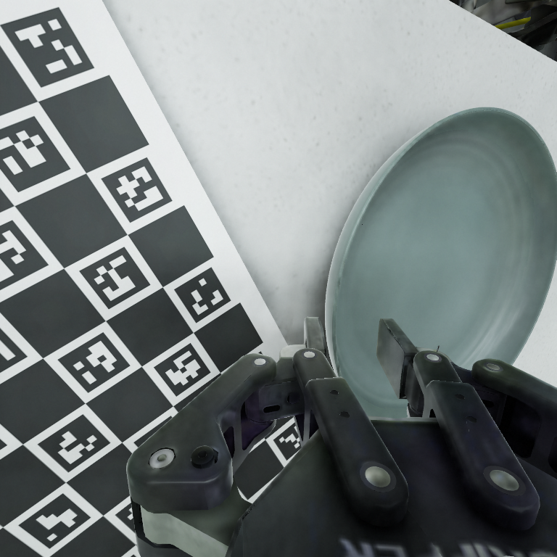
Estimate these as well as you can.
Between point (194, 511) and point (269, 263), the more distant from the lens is point (269, 263).
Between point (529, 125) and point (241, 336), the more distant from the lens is point (529, 125).
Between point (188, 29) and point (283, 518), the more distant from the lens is point (188, 29).
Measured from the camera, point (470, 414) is 8.4cm away.
